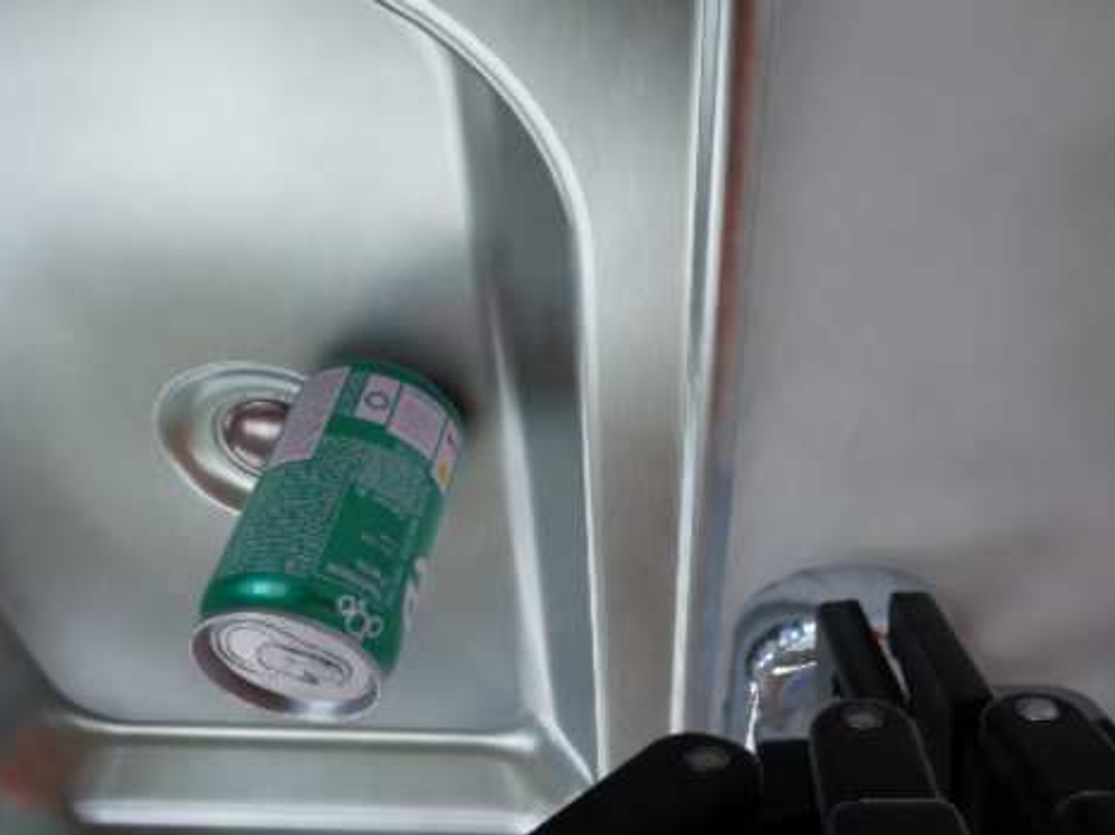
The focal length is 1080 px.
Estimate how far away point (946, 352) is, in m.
0.204
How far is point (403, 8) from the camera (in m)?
0.160
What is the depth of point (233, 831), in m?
0.516
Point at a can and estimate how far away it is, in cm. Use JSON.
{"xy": [276, 642], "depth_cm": 29.5}
